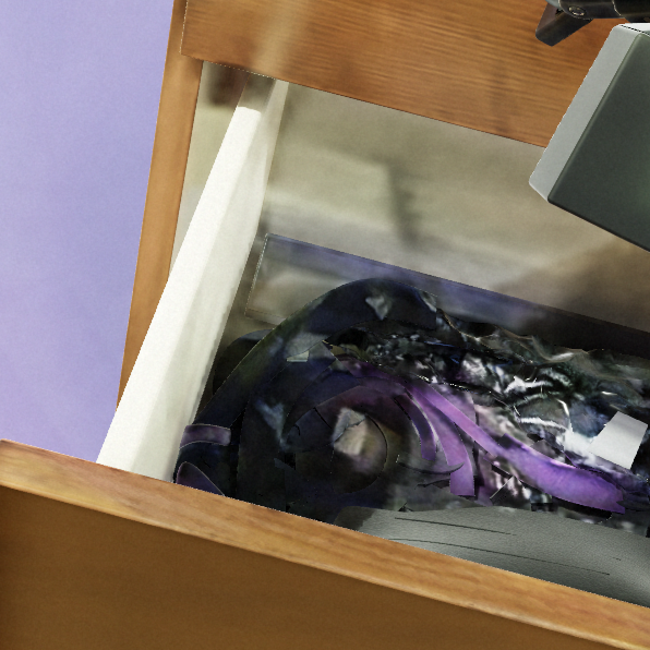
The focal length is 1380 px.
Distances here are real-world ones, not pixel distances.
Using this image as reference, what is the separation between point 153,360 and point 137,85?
64.0cm

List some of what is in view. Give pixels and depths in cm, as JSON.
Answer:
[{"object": "crumpled bags", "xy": [642, 422], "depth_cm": 63.0}]

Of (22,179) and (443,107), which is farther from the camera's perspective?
(22,179)

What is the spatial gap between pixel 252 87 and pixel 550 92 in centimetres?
12.6

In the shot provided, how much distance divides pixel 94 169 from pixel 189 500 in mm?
763

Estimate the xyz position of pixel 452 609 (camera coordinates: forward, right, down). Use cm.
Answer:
(38.2, 3.5, 7.8)

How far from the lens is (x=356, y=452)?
2.068 feet

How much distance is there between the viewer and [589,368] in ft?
2.156

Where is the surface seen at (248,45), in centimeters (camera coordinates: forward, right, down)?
(53.7, -3.0, -10.9)

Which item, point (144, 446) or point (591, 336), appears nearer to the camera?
point (144, 446)

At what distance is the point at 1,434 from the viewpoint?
134.8 centimetres

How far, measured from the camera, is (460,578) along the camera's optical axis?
38.6 centimetres

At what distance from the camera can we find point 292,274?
0.692 m

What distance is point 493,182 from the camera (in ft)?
2.267

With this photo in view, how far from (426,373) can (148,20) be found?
465mm

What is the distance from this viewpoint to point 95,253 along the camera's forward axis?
46.22 inches

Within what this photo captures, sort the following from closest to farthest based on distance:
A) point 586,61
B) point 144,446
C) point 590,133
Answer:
point 590,133, point 144,446, point 586,61

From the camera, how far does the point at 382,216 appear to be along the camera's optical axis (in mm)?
717
